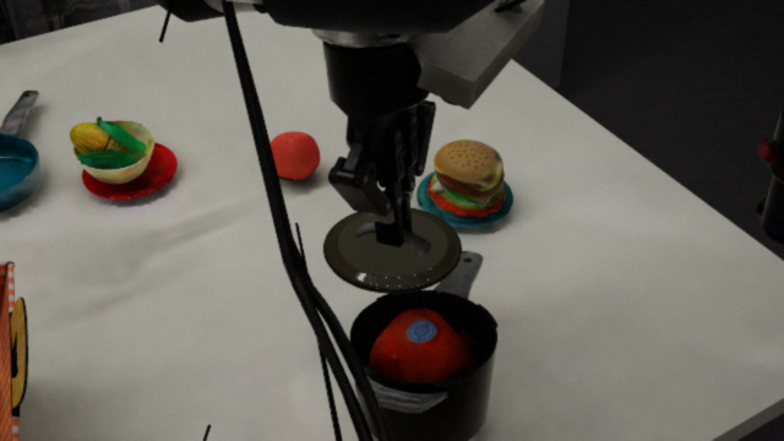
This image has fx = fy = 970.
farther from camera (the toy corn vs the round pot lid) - The toy corn
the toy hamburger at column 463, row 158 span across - 0.069 m
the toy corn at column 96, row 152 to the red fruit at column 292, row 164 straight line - 0.199 m
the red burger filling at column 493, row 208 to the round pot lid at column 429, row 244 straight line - 0.212 m
